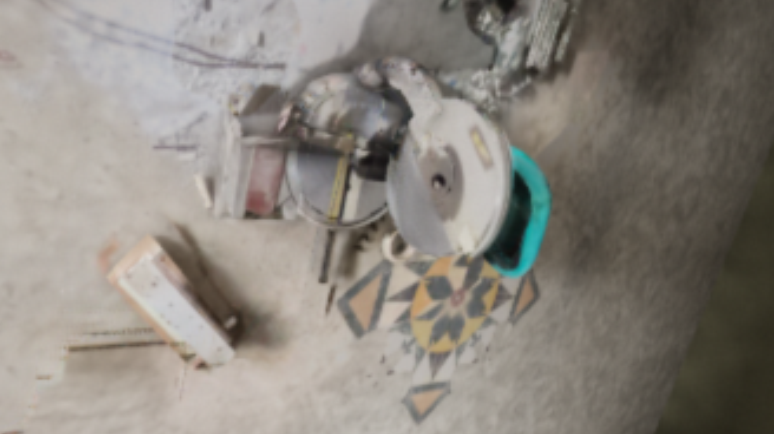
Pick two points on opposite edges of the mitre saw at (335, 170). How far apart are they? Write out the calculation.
Actual size ≈ 62.3 cm
Edges: (217, 173), (537, 165)
Size in pixels = √((537 - 217)² + (173 - 165)²) = 320 px
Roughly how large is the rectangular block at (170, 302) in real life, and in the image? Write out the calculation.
Actual size ≈ 28.7 cm
Edges: (126, 255), (226, 362)
Size in pixels = √((226 - 126)² + (362 - 255)²) = 146 px
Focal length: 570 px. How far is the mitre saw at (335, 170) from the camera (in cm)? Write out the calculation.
Depth = focal length · actual size / size in pixels = 570 · 62.3 / 320 = 111.0 cm
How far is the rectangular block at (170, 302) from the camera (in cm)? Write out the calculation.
Depth = focal length · actual size / size in pixels = 570 · 28.7 / 146 = 112.0 cm
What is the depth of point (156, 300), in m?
1.026
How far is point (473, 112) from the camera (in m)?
0.989
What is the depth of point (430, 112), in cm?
103.8
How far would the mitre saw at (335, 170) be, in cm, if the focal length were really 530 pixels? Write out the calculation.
Depth = focal length · actual size / size in pixels = 530 · 62.3 / 320 = 103.2 cm
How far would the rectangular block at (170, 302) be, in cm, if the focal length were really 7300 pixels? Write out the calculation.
Depth = focal length · actual size / size in pixels = 7300 · 28.7 / 146 = 1435.0 cm
